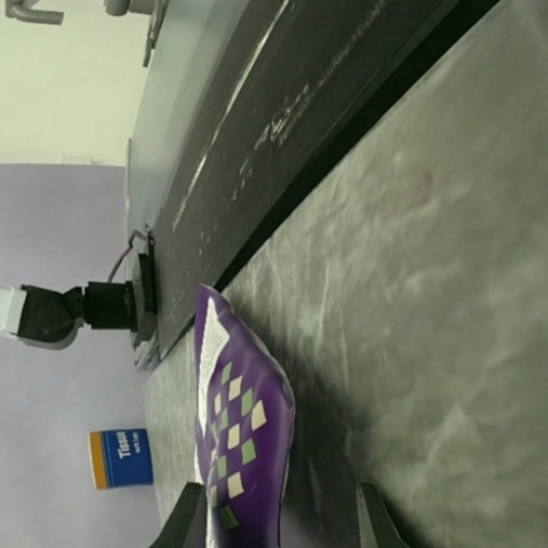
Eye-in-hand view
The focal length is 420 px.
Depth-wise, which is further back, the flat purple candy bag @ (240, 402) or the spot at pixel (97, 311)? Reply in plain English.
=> From the camera's viewpoint, the farther of the flat purple candy bag @ (240, 402) and the spot at pixel (97, 311) is the spot at pixel (97, 311).
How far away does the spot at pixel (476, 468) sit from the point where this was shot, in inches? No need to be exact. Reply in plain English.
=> Seen from the camera, the spot at pixel (476, 468) lies at a depth of 3 in.
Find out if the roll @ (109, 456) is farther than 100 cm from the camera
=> no
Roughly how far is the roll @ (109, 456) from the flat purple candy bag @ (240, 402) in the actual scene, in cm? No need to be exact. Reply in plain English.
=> Between the roll @ (109, 456) and the flat purple candy bag @ (240, 402), the distance is 59 cm.
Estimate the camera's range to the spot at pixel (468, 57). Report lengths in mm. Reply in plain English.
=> The z-distance from the camera to the spot at pixel (468, 57) is 92 mm.
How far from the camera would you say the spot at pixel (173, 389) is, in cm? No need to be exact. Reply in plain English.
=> The distance between the lens and the spot at pixel (173, 389) is 43 cm.
